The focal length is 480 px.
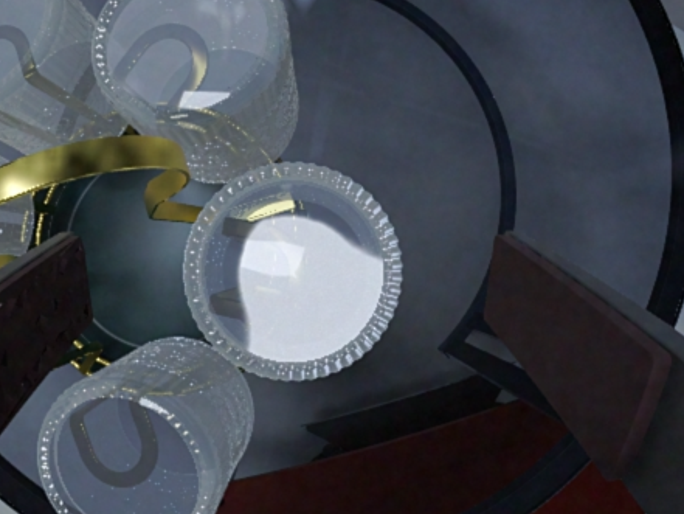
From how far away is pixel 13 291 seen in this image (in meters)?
0.06

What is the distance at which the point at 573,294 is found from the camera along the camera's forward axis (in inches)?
2.66

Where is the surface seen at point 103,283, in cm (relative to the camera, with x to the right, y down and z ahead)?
(-16.0, 1.6, 29.8)

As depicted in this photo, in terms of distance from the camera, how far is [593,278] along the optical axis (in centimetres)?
7.2

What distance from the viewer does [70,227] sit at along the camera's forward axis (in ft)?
0.97

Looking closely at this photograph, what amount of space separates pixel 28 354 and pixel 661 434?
0.09 metres

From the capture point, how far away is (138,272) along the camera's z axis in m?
0.30

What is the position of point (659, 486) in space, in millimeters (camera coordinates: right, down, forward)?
(40, 27, 46)

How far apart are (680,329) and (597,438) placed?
1.03 meters

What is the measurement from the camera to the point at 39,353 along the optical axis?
7.1cm

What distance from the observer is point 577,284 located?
0.231ft

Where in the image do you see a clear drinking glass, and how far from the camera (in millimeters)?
(227,56), 149 millimeters

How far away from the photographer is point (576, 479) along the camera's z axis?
1.716 ft
